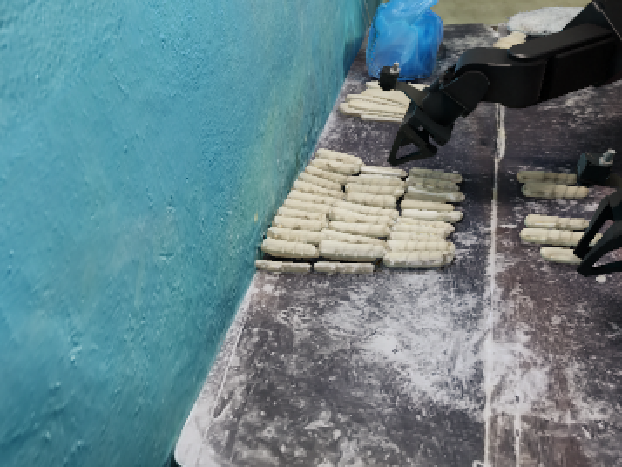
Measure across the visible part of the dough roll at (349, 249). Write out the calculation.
Actual span ~ 10.0 cm
Edges: (317, 247), (386, 253)
Apparent span = sqrt((386 - 317)**2 + (253 - 247)**2) = 69 px
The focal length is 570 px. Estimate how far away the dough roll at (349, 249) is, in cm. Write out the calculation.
Depth = focal length * actual span / apparent span = 570 * 10.0 / 69 = 82.6 cm
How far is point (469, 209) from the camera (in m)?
0.912
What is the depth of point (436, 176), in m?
0.977
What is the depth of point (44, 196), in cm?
43.2
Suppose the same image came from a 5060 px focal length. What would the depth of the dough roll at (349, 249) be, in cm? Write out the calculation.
Depth = focal length * actual span / apparent span = 5060 * 10.0 / 69 = 733.3 cm
